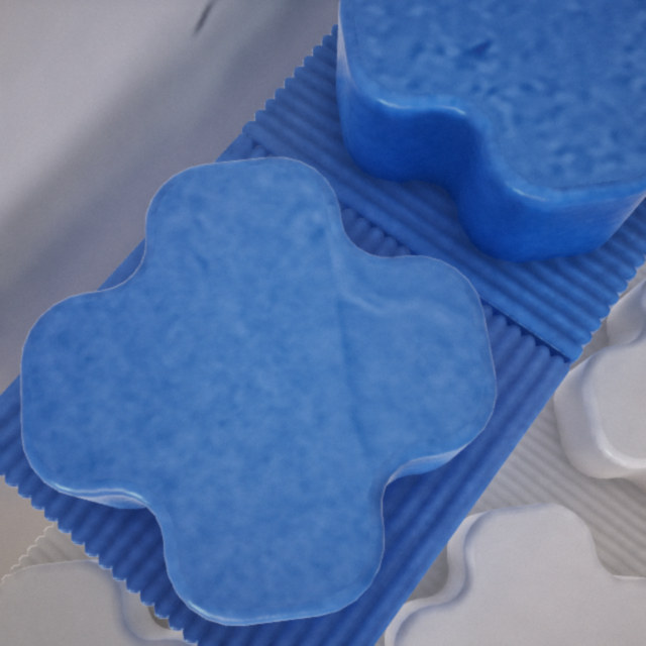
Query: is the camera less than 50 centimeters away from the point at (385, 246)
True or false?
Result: True.
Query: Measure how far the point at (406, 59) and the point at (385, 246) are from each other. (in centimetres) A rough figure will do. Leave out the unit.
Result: 7
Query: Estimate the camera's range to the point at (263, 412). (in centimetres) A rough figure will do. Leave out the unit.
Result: 22
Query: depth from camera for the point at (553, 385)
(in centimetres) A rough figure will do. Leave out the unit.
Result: 27
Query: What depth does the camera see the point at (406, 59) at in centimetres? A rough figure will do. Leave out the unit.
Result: 25
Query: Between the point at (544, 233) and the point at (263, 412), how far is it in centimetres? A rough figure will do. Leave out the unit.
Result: 11
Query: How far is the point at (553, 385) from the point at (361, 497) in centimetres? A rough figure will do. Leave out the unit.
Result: 9
